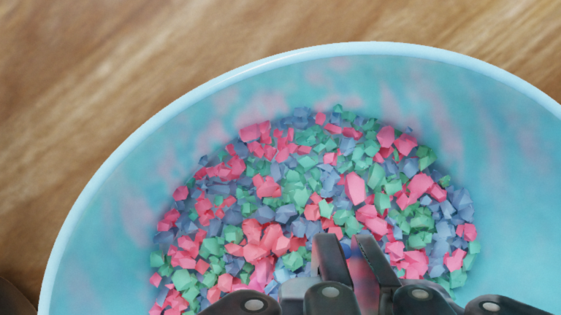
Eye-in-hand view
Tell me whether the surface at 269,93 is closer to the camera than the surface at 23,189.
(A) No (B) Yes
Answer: (B) Yes
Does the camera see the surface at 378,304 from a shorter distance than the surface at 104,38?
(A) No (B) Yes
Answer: (B) Yes
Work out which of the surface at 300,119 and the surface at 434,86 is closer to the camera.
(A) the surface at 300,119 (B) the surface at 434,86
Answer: (B) the surface at 434,86
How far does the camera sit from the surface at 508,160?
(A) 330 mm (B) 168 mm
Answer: (B) 168 mm
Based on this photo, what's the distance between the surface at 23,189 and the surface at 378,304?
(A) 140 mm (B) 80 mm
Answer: (A) 140 mm
